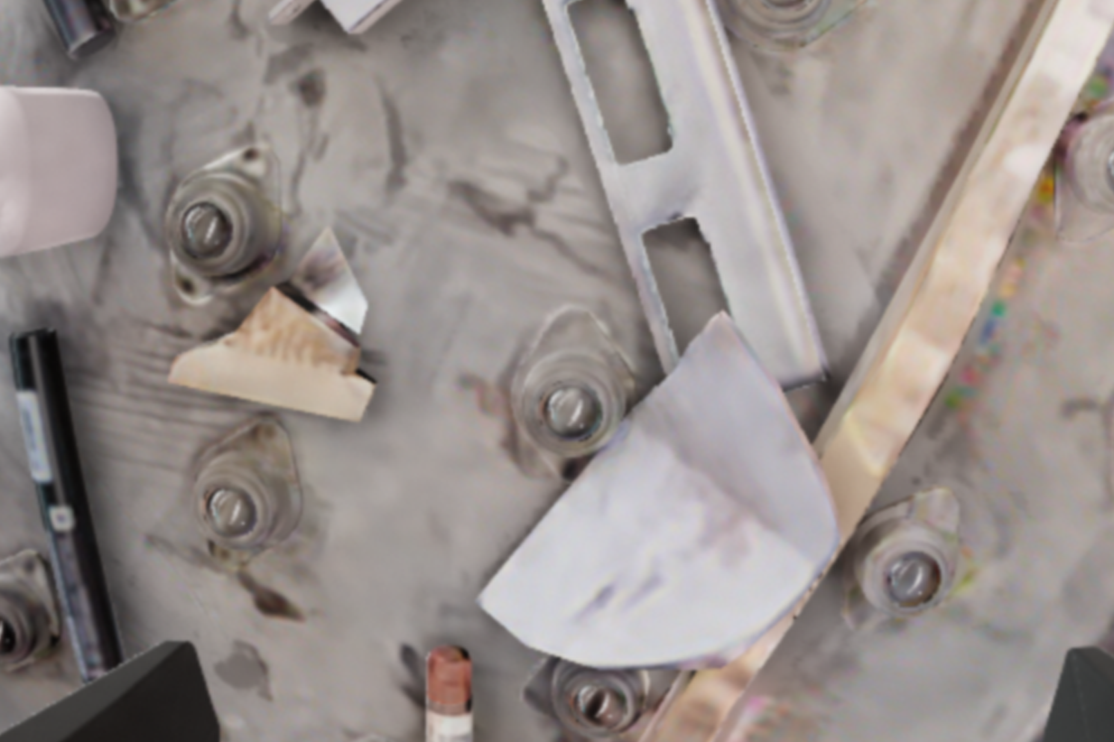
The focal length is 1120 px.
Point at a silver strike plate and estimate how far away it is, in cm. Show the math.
Location: (727, 162)
Opposite edges: (601, 179), (755, 128)
Apparent size = sqrt((755 - 601)^2 + (179 - 128)^2) = 162 px
Actual size ≈ 3.9 cm
Depth = focal length * actual size / apparent size = 1120 * 3.9 / 162 = 27.0 cm
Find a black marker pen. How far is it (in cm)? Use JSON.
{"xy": [104, 653], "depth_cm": 28.5}
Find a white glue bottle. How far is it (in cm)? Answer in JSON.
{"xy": [14, 196], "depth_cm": 22.4}
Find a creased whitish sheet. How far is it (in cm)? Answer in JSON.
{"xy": [695, 485], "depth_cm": 27.9}
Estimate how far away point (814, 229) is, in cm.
27.9
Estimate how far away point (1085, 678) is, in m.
0.10
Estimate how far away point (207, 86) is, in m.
0.27
